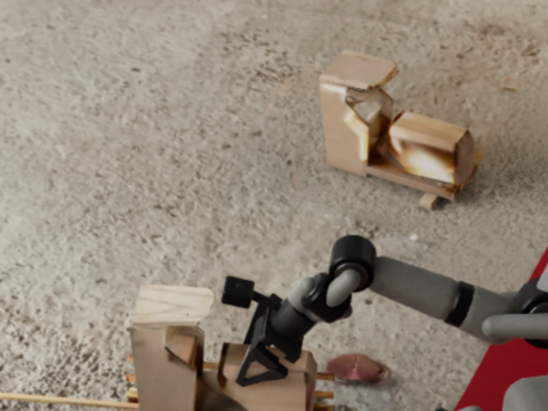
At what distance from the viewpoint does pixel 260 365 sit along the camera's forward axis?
3.700m

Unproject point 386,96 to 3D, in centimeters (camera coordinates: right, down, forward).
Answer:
(19.6, -19.0, 449.1)

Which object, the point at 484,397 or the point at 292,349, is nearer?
the point at 292,349

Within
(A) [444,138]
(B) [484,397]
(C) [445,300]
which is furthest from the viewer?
(A) [444,138]

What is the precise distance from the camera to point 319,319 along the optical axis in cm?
363.9

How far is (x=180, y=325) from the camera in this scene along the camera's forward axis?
3.754 m

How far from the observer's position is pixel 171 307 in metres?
3.676

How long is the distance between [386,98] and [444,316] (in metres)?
0.954

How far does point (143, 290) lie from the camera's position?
3715 millimetres

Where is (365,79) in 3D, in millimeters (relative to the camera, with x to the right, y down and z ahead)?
(157, -215, 4401)

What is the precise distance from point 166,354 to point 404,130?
2.974ft

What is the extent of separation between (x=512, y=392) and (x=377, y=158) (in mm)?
821

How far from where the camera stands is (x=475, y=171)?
14.709 feet

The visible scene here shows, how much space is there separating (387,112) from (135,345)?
3.264 feet

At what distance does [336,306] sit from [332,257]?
68mm

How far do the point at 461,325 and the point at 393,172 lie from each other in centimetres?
88.2

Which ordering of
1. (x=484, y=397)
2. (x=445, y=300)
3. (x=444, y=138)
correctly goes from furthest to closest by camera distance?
1. (x=444, y=138)
2. (x=484, y=397)
3. (x=445, y=300)

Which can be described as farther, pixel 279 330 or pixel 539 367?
pixel 539 367

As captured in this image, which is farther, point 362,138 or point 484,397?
point 362,138

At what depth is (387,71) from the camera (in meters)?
4.423

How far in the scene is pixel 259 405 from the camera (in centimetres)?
372.5

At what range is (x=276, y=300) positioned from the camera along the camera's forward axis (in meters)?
3.708

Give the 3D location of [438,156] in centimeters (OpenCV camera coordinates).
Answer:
(28.2, -8.3, 440.1)
